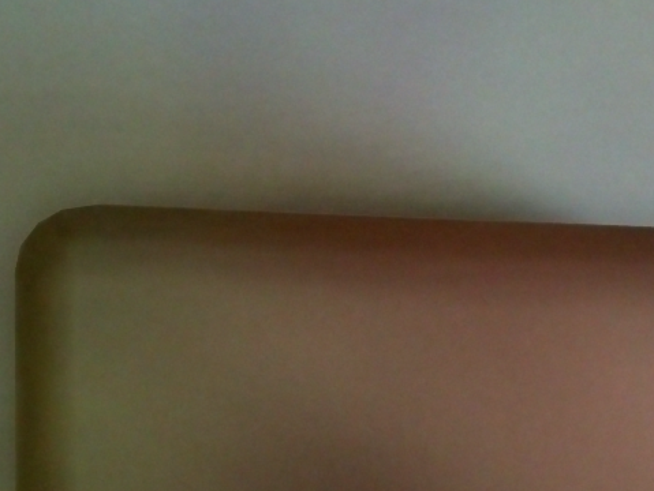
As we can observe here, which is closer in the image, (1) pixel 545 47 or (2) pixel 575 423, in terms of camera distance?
(2) pixel 575 423

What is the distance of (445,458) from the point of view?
0.270ft

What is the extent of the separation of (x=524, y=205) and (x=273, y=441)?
0.155 feet

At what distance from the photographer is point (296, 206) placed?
0.117m

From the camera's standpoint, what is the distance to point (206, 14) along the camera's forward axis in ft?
0.389

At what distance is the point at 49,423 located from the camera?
86 millimetres

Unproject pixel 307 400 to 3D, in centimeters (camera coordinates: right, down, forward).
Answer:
(-0.2, 1.4, 8.4)

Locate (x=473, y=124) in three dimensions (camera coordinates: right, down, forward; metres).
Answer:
(0.018, -0.015, 0.115)

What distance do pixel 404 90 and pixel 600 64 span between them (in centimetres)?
2.4

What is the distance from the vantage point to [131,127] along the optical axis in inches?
4.71

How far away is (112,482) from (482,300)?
0.037m

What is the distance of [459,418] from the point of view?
82 millimetres

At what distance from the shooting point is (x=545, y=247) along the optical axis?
3.32 inches

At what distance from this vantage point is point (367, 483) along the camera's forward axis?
8.3 cm

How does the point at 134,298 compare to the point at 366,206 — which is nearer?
the point at 134,298

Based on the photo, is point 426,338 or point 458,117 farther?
point 458,117

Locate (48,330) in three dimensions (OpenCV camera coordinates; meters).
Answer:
(-0.025, 0.008, 0.087)

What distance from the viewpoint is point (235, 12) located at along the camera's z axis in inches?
4.66

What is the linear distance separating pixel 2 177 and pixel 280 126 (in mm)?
36

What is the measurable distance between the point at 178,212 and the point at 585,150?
0.051 m
